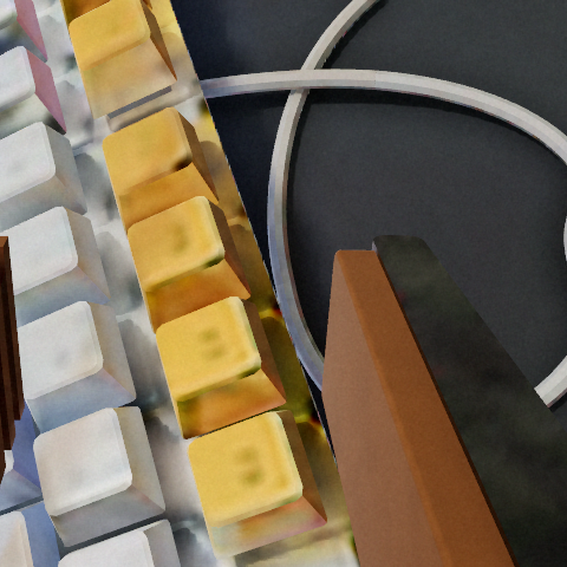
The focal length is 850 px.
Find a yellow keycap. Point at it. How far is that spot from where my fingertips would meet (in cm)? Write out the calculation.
Where the fingertips would meet: pixel (173, 322), depth ~ 7.0 cm
Yellow keycap: pixel (271, 458), depth ~ 11.3 cm
Ahead = object depth - fingertip depth = 11.3 - 7.0 = 4.3 cm
Right of the fingertips ~ 1.2 cm
Down from the fingertips ~ 2.0 cm
Total distance = sqrt(ahead**2 + right**2 + down**2) = sqrt(4.3**2 + 1.2**2 + 2.0**2) = 4.9 cm
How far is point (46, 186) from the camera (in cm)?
14.4
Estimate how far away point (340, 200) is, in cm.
16.6
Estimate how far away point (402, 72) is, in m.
0.17
